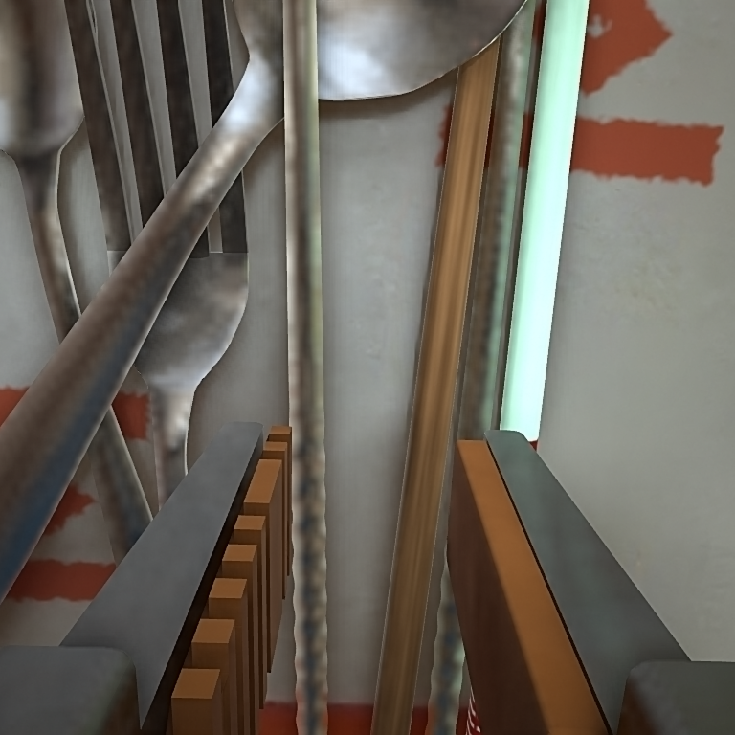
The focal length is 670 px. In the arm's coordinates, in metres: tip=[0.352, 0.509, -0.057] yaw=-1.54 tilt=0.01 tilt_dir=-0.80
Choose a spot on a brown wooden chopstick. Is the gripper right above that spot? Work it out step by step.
Brown wooden chopstick: pixel (403, 676)
Going straight down, the gripper lands at: (368, 379)
Gap right in the image ~ 0.007 m
Gap up in the image ~ -0.052 m
Image right, in the arm's axes = (cos(yaw), sin(yaw)) = (cos(-1.54), sin(-1.54)) = (0.031, -1.000)
Image up, in the arm's axes = (-sin(yaw), cos(yaw)) = (1.000, 0.031)
Move = gap right * image right + gap up * image up = 0.007 * (0.031, -1.000) + (-0.052) * (1.000, 0.031) = (-0.052, -0.009) m
Goal = tip + move = (0.352, 0.509) + (-0.052, -0.009) = (0.300, 0.500) m
Distance to move = sqrt((-0.052)**2 + (-0.009)**2) = 0.053 m
Lined up (within 0.02 m)? 0.053 >= 0.02, so no
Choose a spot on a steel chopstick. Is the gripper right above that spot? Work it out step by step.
Steel chopstick: pixel (299, 280)
Going straight down, the gripper lands at: (368, 379)
Gap right in the image ~ -0.010 m
Gap up in the image ~ 0.017 m
Image right, in the arm's axes = (cos(yaw), sin(yaw)) = (cos(-1.54), sin(-1.54)) = (0.031, -1.000)
Image up, in the arm's axes = (-sin(yaw), cos(yaw)) = (1.000, 0.031)
Move = gap right * image right + gap up * image up = -0.010 * (0.031, -1.000) + 0.017 * (1.000, 0.031) = (0.017, 0.011) m
Goal = tip + move = (0.352, 0.509) + (0.017, 0.011) = (0.369, 0.520) m
Distance to move = sqrt(0.017**2 + 0.011**2) = 0.02025 m
Lined up (within 0.02 m)? 0.02025 >= 0.02, so no
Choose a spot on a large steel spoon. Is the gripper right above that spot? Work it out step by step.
Large steel spoon: pixel (102, 351)
Going straight down, the gripper lands at: (368, 379)
Gap right in the image ~ -0.038 m
Gap up in the image ~ 0.007 m
Image right, in the arm's axes = (cos(yaw), sin(yaw)) = (cos(-1.54), sin(-1.54)) = (0.031, -1.000)
Image up, in the arm's axes = (-sin(yaw), cos(yaw)) = (1.000, 0.031)
Move = gap right * image right + gap up * image up = -0.038 * (0.031, -1.000) + 0.007 * (1.000, 0.031) = (0.006, 0.038) m
Goal = tip + move = (0.352, 0.509) + (0.006, 0.038) = (0.358, 0.547) m
Distance to move = sqrt(0.006**2 + 0.038**2) = 0.038 m
Lined up (within 0.02 m)? 0.038 >= 0.02, so no
